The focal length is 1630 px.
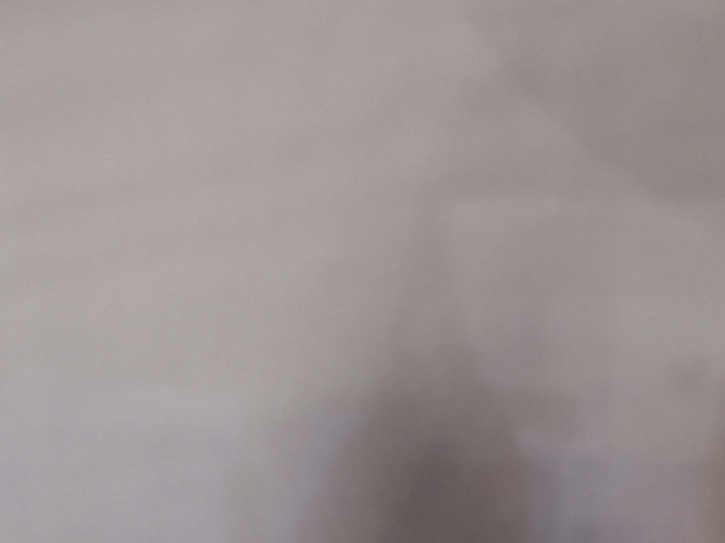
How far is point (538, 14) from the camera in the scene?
16.4cm

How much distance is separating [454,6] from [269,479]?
5.1 centimetres

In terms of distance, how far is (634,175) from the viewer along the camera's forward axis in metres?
0.165

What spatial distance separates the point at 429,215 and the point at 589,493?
0.033m

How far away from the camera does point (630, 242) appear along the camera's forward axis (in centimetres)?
16.5

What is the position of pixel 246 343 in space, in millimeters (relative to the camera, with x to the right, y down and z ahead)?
(-12, 7, 164)

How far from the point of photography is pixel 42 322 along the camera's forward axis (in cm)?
16.3

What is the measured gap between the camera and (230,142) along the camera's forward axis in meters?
0.163

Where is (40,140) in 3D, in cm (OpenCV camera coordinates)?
(-3.2, -1.3, 16.3)

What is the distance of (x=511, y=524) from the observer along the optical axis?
6.51 inches

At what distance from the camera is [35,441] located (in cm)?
16.3

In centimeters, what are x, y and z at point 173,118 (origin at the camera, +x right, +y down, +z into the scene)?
(-1.9, -1.5, 16.3)

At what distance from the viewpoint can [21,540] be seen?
0.164 m

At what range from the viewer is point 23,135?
162 millimetres

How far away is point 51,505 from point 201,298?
0.026 m

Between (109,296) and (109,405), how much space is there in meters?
0.011
